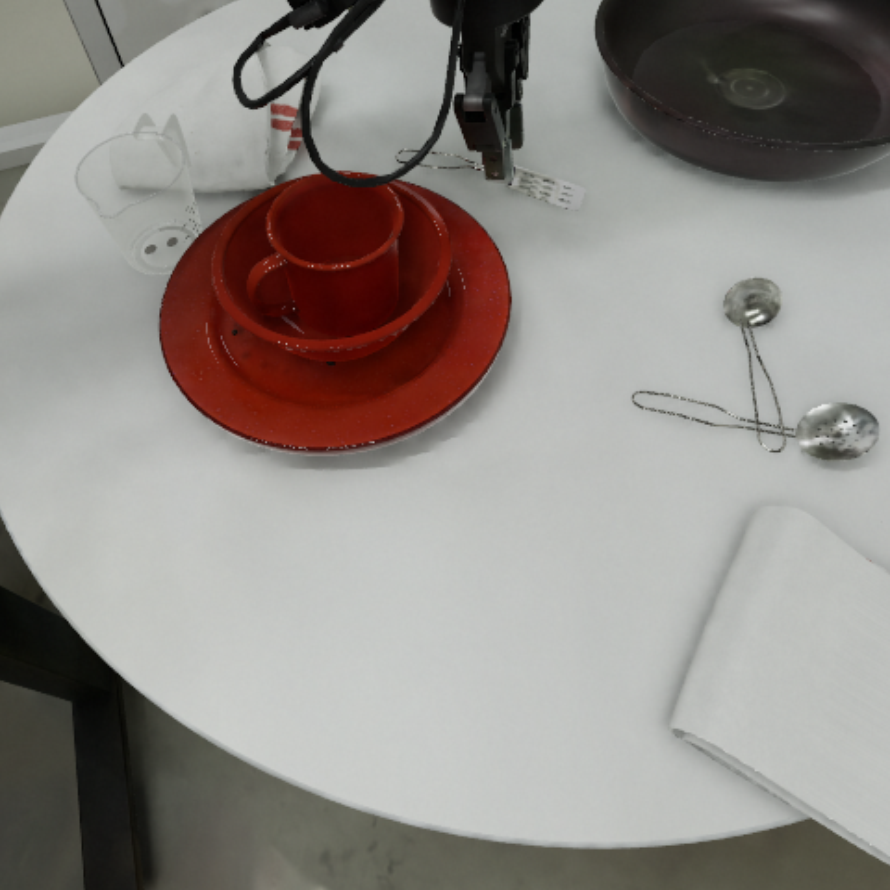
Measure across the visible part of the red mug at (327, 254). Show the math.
Physical size: about 9.0 cm
Endpoints: (270, 243), (398, 268)
Size in the image = sqrt((398 - 270)^2 + (268 - 243)^2) = 130 px
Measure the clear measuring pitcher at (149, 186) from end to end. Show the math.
Physical size: about 9.9 cm
Endpoints: (115, 135), (189, 244)
Size in the image = sqrt((189 - 115)^2 + (244 - 135)^2) = 132 px
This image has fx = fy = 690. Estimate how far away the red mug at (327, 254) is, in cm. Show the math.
Depth = focal length * physical size / size in the image = 690 * 9.0 / 130 = 47.8 cm
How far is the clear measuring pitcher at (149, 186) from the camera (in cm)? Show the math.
Depth = focal length * physical size / size in the image = 690 * 9.9 / 132 = 51.8 cm
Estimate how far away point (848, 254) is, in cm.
54.4
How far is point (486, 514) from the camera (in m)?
0.444
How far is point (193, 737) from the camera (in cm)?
105.1
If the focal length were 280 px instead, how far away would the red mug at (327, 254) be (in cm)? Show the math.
Depth = focal length * physical size / size in the image = 280 * 9.0 / 130 = 19.4 cm
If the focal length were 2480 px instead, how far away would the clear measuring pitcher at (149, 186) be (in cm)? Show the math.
Depth = focal length * physical size / size in the image = 2480 * 9.9 / 132 = 186.0 cm
